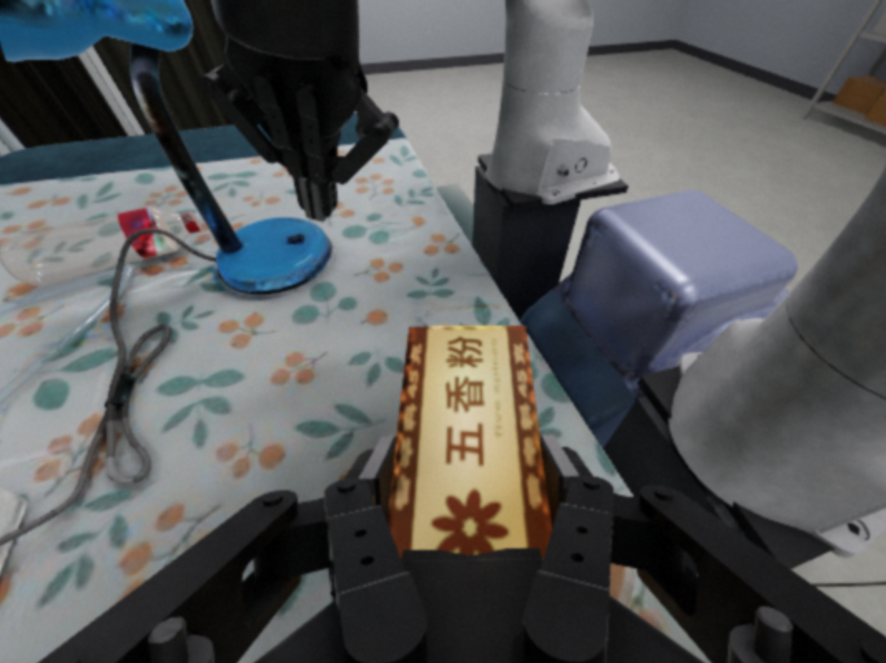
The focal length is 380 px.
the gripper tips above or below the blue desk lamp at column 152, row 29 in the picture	below
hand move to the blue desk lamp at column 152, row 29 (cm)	left by 26, then up by 28, then forward by 20
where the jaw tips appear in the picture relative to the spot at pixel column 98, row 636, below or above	above
